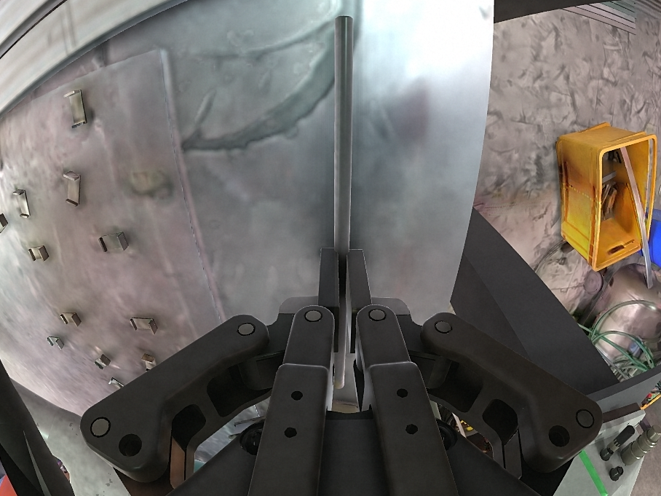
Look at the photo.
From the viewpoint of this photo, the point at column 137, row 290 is 15.0 centimeters away.
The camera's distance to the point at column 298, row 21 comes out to 9.3 centimeters.
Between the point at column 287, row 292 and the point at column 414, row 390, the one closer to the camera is the point at column 414, row 390.
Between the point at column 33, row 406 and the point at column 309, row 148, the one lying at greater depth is the point at column 33, row 406.
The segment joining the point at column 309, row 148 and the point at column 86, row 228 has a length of 12.3 centimeters.
